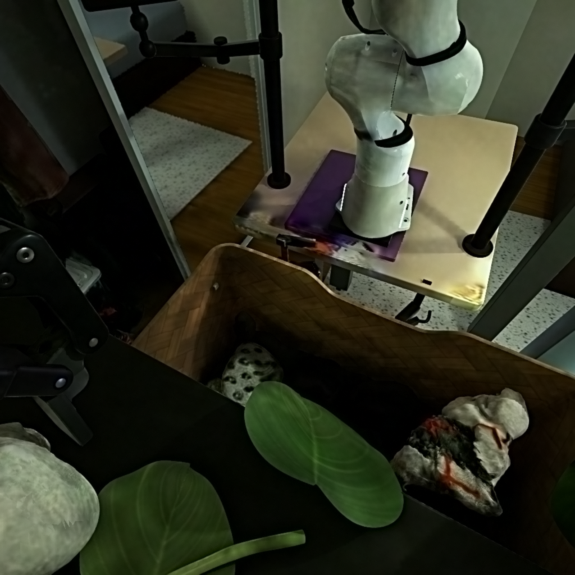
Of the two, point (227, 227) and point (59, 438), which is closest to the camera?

point (59, 438)

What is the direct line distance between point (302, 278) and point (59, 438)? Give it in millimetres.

about 208 millimetres

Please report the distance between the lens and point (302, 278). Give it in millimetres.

about 323 millimetres

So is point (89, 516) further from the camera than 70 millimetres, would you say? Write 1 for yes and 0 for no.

1

